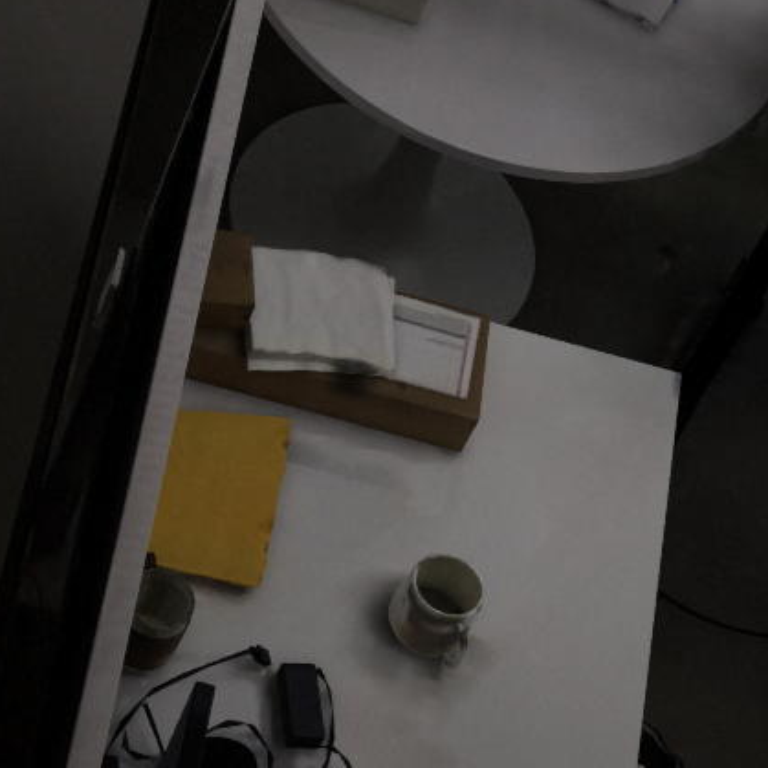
Prompt: What's the depth of the long cardboard box in this frame?
1: 2.98 m
2: 1.98 m
3: 4.47 m
Response: 3

Prompt: depth from camera for the cream mug
1: 4.38 m
2: 2.83 m
Response: 1

Prompt: please estimate depth for the power brick
1: 1.50 m
2: 2.50 m
3: 4.18 m
4: 6.97 m
Response: 3

Prompt: Let's figure out how wide the cream mug is.
1: 0.29 m
2: 0.17 m
3: 0.10 m
4: 0.06 m
Response: 3

